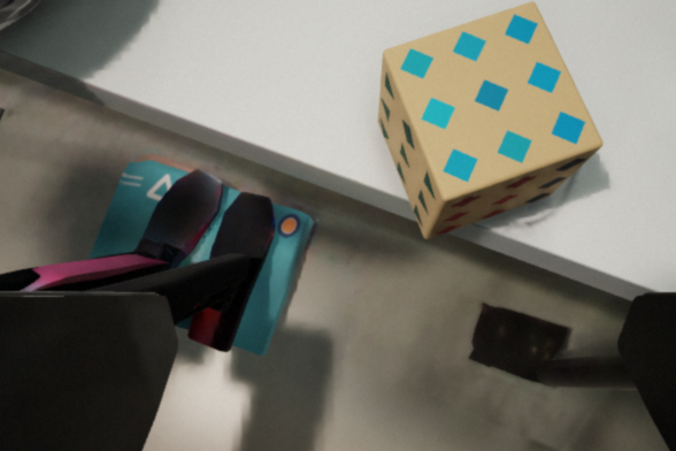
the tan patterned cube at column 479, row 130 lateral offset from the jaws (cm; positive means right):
+3.4
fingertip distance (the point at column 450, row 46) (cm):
13.4
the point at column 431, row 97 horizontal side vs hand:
right
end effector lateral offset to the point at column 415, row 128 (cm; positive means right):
+1.3
